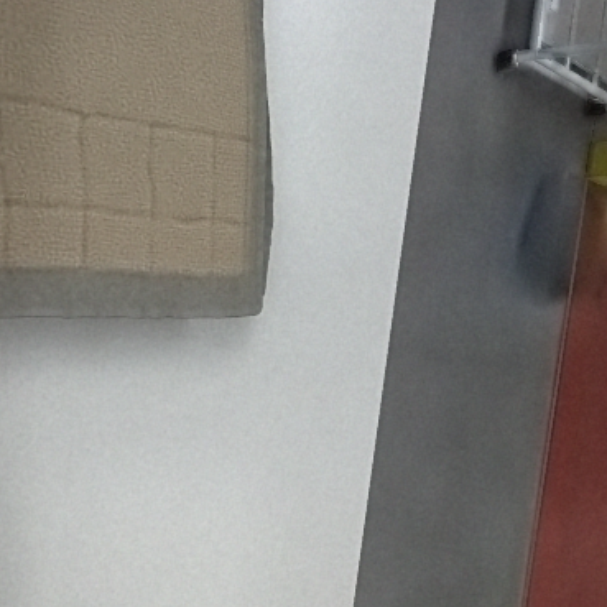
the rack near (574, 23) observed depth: 1.86 meters.
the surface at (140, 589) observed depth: 0.36 meters.
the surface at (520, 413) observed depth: 1.98 meters.
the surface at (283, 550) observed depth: 0.41 meters.
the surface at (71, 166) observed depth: 0.30 meters.
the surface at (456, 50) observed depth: 1.73 meters.
